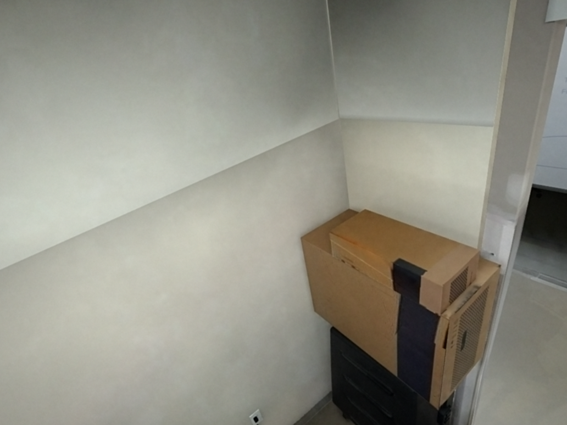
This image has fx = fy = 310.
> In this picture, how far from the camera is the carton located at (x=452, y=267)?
1042 millimetres
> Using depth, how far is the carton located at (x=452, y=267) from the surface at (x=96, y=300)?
1229 millimetres
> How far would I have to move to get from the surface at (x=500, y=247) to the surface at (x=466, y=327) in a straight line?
317 millimetres
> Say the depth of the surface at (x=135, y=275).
1130 millimetres
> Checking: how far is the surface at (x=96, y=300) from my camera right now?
1066 millimetres
